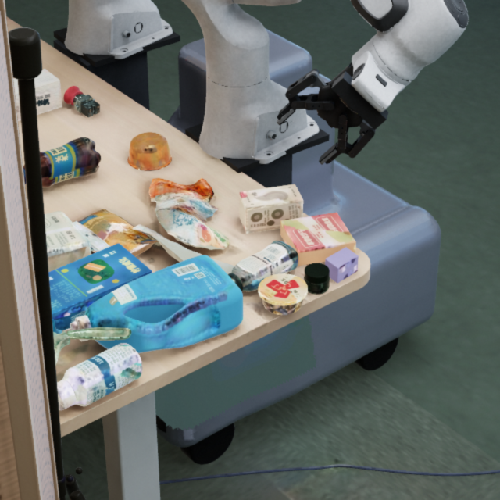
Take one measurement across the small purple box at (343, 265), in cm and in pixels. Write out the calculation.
Actual size: about 4.1 cm
Edges: (336, 253), (349, 275)
Size in the image = sqrt((349 - 336)^2 + (275 - 253)^2) = 26 px
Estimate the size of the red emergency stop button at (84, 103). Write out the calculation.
Actual size: about 7.5 cm
Edges: (66, 90), (97, 113)
Size in the image = sqrt((97 - 66)^2 + (113 - 90)^2) = 39 px
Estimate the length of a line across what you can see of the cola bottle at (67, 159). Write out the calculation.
Actual size: about 5.9 cm
Edges: (63, 145), (73, 177)
Size in the image = sqrt((73 - 63)^2 + (177 - 145)^2) = 34 px
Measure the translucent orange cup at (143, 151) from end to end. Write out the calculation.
Actual size: about 7.1 cm
Edges: (129, 151), (169, 151)
Size in the image = 169 - 129 = 40 px
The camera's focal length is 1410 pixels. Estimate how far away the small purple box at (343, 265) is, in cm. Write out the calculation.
Depth = focal length * actual size / size in the image = 1410 * 4.1 / 26 = 222.3 cm
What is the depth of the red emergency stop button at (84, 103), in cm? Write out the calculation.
Depth = focal length * actual size / size in the image = 1410 * 7.5 / 39 = 271.2 cm
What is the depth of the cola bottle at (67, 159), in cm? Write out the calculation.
Depth = focal length * actual size / size in the image = 1410 * 5.9 / 34 = 244.7 cm
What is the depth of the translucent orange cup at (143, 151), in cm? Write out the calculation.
Depth = focal length * actual size / size in the image = 1410 * 7.1 / 40 = 250.3 cm
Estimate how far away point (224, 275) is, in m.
2.113
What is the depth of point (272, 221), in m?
2.330
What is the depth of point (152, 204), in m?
2.407
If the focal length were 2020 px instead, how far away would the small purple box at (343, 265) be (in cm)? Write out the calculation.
Depth = focal length * actual size / size in the image = 2020 * 4.1 / 26 = 318.5 cm
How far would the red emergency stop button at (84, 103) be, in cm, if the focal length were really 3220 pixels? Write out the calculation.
Depth = focal length * actual size / size in the image = 3220 * 7.5 / 39 = 619.2 cm
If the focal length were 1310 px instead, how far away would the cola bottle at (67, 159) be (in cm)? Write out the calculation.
Depth = focal length * actual size / size in the image = 1310 * 5.9 / 34 = 227.3 cm
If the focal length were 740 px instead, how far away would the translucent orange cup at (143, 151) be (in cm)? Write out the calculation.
Depth = focal length * actual size / size in the image = 740 * 7.1 / 40 = 131.3 cm
